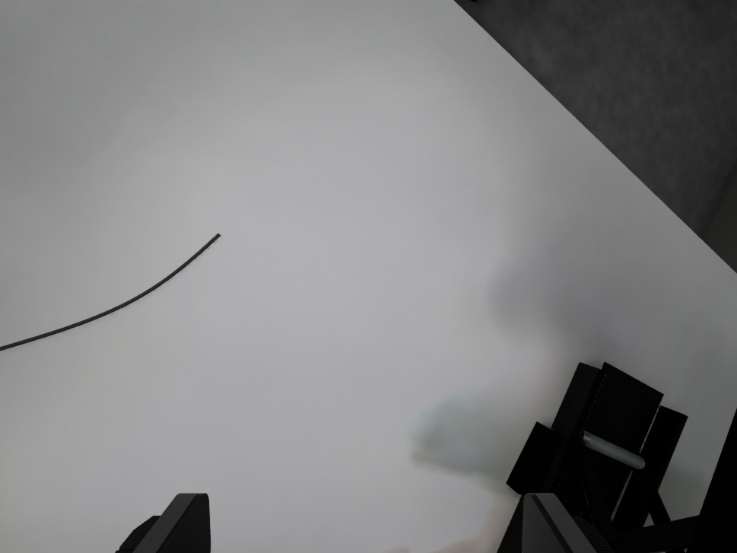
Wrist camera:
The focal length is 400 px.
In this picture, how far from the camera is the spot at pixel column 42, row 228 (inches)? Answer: Somewhere near 17.6 in.
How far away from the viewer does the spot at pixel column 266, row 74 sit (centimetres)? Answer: Estimated at 50.4 cm.
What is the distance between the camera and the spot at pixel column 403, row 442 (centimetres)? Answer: I'd say 59.7 cm.
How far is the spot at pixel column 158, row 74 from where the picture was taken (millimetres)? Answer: 469 mm.
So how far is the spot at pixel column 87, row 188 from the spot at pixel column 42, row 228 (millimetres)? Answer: Around 65 mm.
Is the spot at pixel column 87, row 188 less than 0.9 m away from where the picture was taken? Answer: yes
